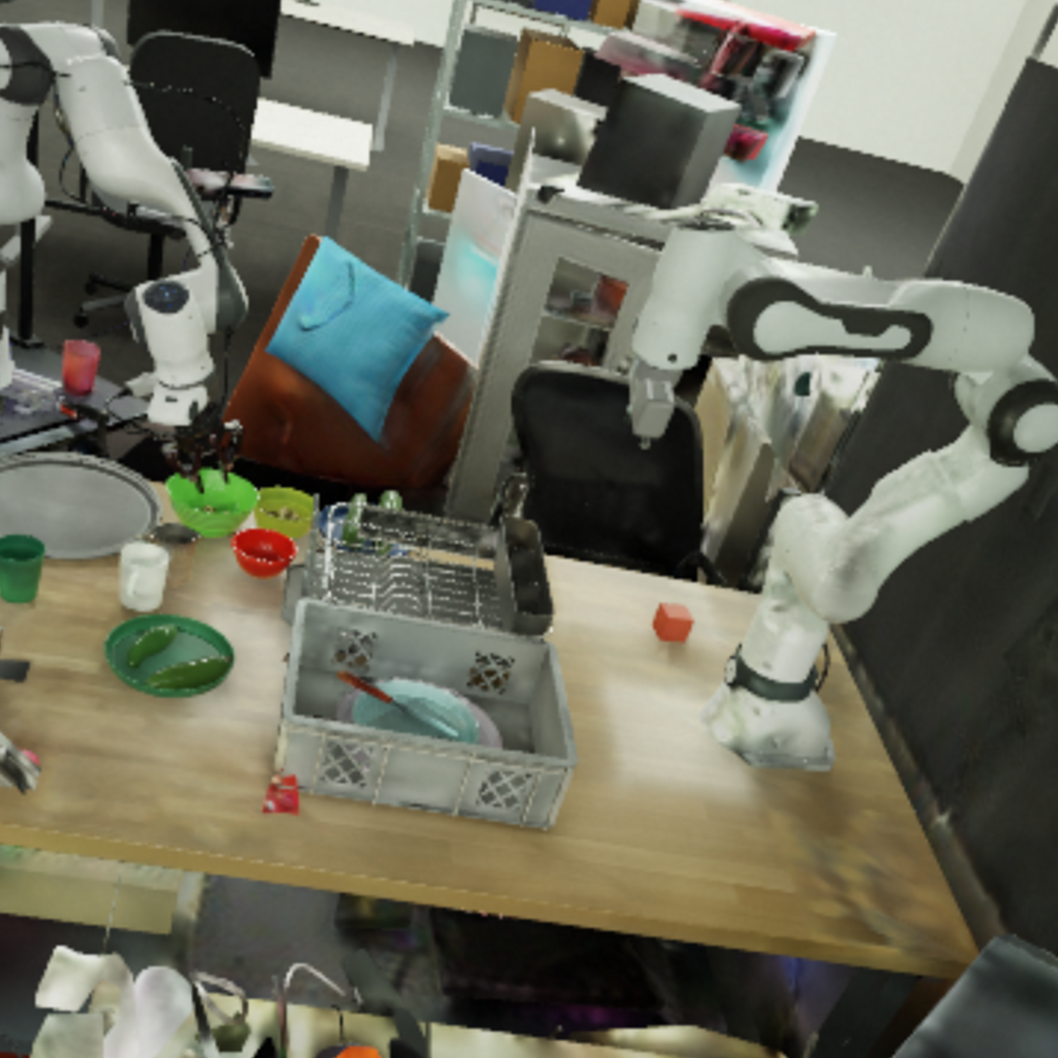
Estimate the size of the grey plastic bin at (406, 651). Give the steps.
Actual size ≈ 39.6 cm
Edges: (284, 691), (576, 742)
Apparent size = √((576 - 284)² + (742 - 691)²) = 296 px
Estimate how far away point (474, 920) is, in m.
2.236
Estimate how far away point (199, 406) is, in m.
1.788
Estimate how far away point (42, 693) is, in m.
1.598
